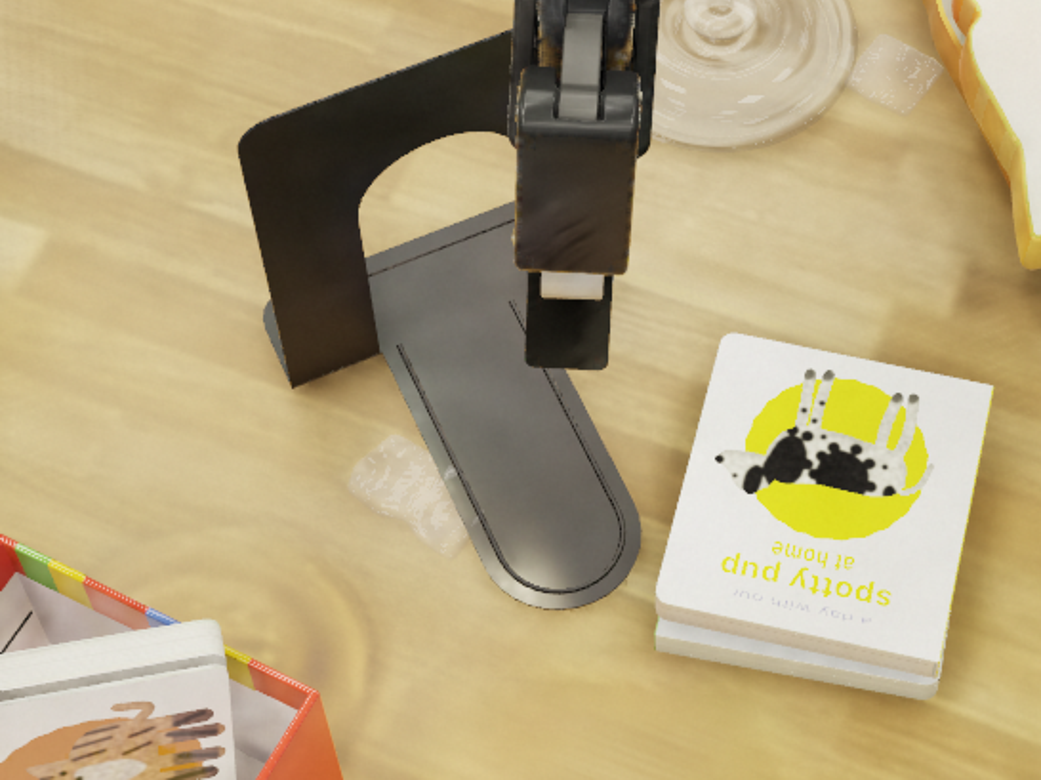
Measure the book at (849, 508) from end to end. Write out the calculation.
True size ~ 8.9 cm
Edge pixels: (685, 474), (964, 532)
Apparent size = sqrt((964 - 685)**2 + (532 - 474)**2) = 285 px
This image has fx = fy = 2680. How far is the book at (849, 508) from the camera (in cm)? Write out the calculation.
Depth = focal length * true size / apparent size = 2680 * 8.9 / 285 = 83.7 cm
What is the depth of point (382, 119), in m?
0.782
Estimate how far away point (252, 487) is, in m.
0.869
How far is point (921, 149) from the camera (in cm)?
94.6
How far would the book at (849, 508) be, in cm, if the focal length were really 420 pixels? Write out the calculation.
Depth = focal length * true size / apparent size = 420 * 8.9 / 285 = 13.1 cm
